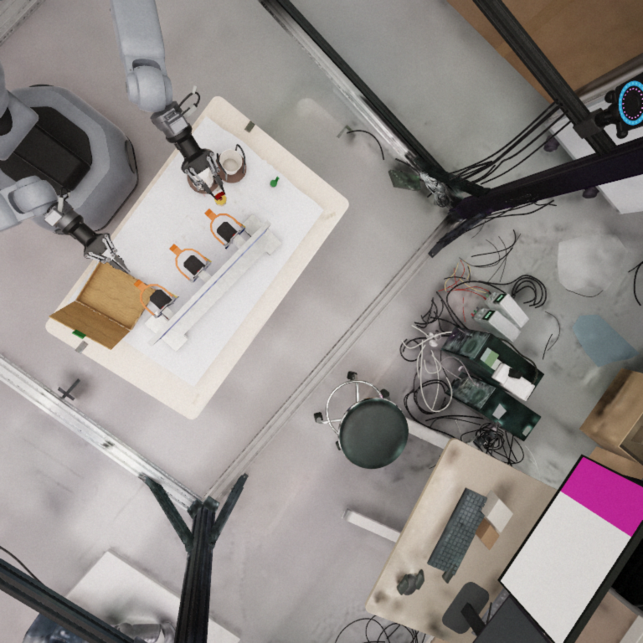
depth reading for pixel (124,502): 2.20m
estimated depth of pixel (601,15): 1.86m
farthest of pixel (138,191) and pixel (120,368): Pixel (138,191)
